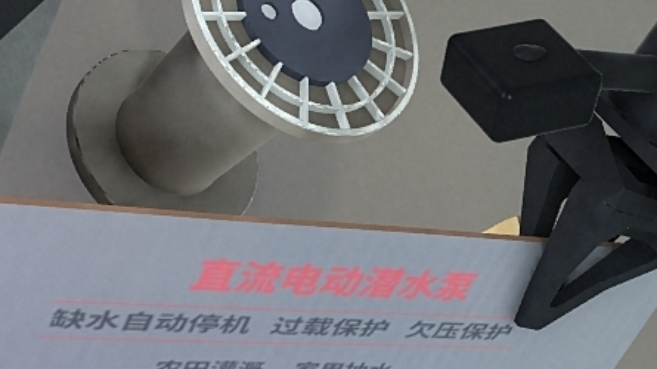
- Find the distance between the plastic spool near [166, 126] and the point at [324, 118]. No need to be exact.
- roughly 0.15 m
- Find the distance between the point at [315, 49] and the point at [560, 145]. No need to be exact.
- roughly 0.47 m
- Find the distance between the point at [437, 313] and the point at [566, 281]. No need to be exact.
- roughly 0.06 m
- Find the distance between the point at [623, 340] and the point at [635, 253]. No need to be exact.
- roughly 0.07 m
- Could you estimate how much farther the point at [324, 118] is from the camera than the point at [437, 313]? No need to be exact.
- I'd say 0.43 m.
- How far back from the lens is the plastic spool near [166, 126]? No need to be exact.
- Roughly 1.11 m from the viewpoint.
